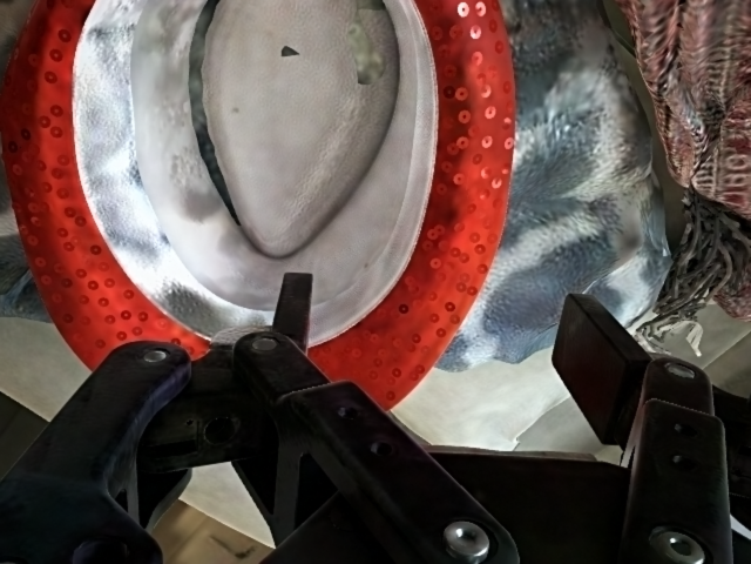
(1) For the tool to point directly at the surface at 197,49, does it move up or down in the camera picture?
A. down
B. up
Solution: B
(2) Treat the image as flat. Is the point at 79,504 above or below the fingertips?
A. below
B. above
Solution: A
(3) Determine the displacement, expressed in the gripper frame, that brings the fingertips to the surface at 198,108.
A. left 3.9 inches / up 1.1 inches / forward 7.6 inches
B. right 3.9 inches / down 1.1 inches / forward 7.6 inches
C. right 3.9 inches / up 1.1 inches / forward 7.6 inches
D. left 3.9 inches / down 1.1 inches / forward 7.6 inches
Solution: A
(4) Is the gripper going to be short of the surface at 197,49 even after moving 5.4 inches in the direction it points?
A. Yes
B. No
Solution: A
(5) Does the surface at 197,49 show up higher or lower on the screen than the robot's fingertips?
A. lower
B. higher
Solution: B
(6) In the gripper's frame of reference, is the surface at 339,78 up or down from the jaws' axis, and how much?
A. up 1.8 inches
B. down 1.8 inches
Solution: A
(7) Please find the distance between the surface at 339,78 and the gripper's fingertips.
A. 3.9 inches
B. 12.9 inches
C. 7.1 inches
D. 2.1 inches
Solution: C
